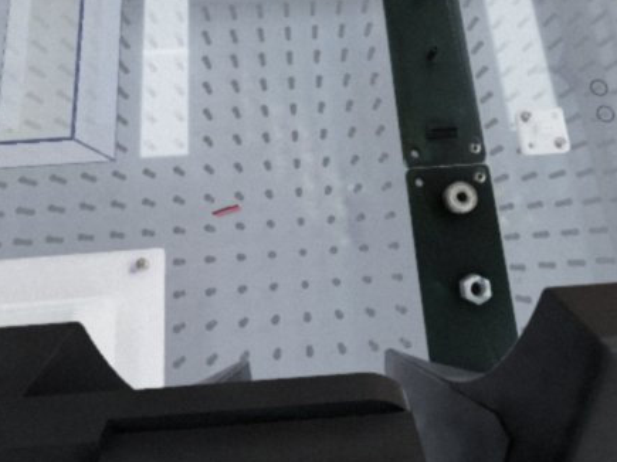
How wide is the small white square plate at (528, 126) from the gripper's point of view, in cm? 4.2cm
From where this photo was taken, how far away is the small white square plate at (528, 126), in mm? 329mm
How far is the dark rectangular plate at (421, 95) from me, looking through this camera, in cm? 33.4cm
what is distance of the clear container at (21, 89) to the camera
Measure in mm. 329mm
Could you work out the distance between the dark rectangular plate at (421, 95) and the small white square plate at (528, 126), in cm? 9.4cm
